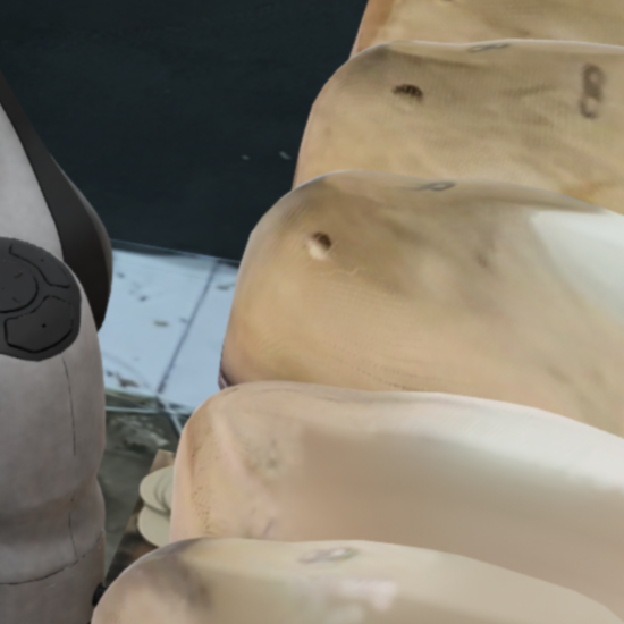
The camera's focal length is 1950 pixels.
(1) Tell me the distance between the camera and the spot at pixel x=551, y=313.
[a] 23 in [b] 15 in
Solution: a
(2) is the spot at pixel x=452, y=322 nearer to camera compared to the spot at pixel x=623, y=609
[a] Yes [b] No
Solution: b
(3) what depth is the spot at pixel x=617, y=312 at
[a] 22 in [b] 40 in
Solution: a
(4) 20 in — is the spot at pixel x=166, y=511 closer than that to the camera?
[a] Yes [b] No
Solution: b
